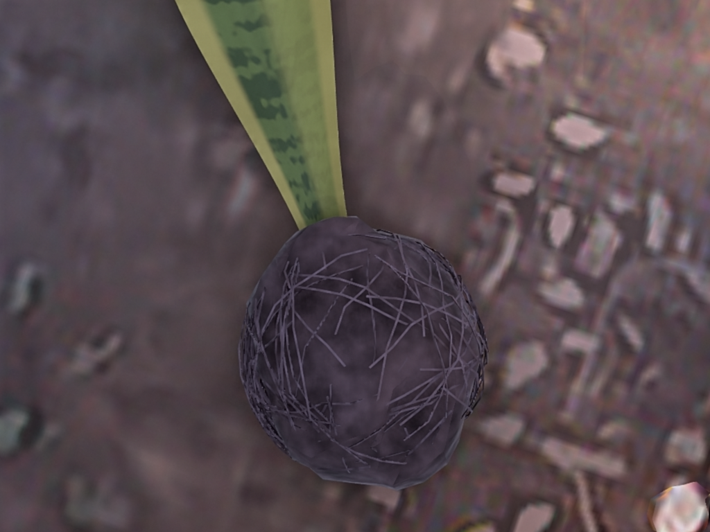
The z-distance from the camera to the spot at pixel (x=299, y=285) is 15.9 centimeters.
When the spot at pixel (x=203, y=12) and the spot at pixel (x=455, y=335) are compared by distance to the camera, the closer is the spot at pixel (x=455, y=335).
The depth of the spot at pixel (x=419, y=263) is 16.5 centimeters.
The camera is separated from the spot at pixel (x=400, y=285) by 15.5 centimeters.
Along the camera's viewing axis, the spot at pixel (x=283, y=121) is 17.7 centimeters out.
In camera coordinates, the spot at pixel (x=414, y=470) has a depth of 15.9 centimeters.
